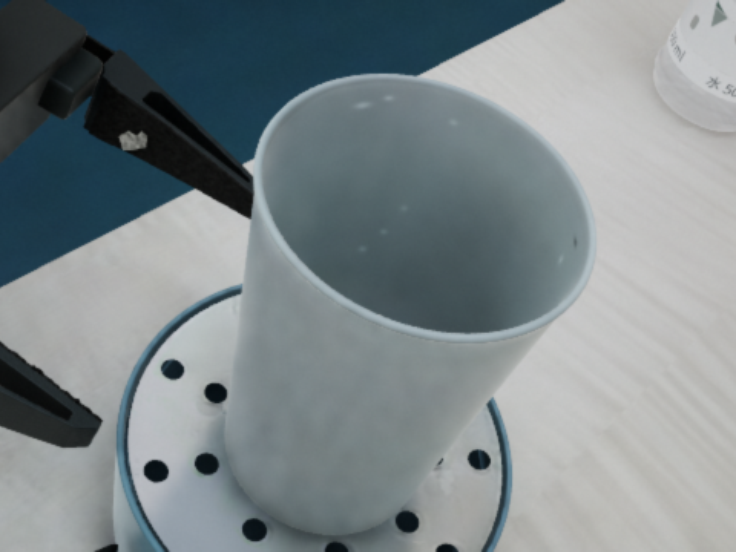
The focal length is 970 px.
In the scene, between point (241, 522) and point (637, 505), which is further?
point (637, 505)

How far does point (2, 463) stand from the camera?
0.308 m

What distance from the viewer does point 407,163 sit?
0.799 feet

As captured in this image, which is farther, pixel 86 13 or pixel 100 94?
pixel 86 13

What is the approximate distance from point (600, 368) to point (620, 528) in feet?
0.227

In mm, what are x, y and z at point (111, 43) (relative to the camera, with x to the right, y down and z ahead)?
(-240, -217, 898)

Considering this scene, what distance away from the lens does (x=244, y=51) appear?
93.7 cm

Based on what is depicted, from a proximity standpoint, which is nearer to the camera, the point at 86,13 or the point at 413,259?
the point at 413,259

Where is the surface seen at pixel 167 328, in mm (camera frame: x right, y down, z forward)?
(-61, 16, 294)

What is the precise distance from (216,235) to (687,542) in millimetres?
213

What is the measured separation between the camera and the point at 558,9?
0.549 m

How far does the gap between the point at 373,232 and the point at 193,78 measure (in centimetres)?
67.7

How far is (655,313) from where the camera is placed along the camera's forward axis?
419mm

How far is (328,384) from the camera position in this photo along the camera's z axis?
20.3 centimetres

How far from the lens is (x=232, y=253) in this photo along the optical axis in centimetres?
38.3

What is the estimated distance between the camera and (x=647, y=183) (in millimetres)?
473

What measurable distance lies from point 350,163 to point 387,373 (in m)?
0.068
